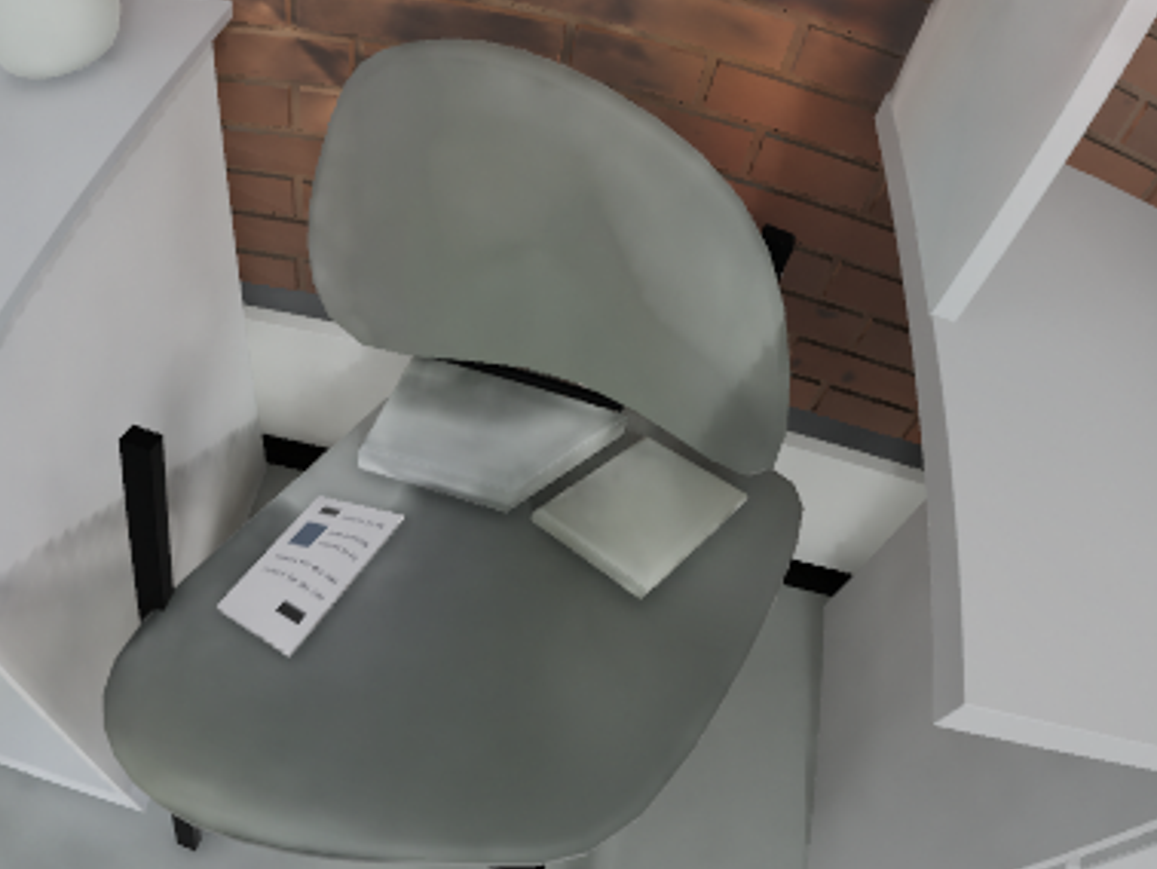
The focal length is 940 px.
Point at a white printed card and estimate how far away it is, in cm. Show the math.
Location: (298, 585)
Endpoints: (281, 538), (343, 590)
Span in pixels = sqrt((343 - 281)**2 + (590 - 538)**2) = 81 px
True span ~ 7.2 cm
Depth = focal length * true span / span in pixels = 940 * 7.2 / 81 = 83.6 cm
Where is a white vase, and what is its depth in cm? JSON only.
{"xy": [38, 16], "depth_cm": 58.0}
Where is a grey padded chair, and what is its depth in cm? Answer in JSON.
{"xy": [378, 726], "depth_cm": 73.3}
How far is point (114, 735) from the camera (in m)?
0.707
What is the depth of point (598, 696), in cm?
76.2
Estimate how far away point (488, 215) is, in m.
0.709
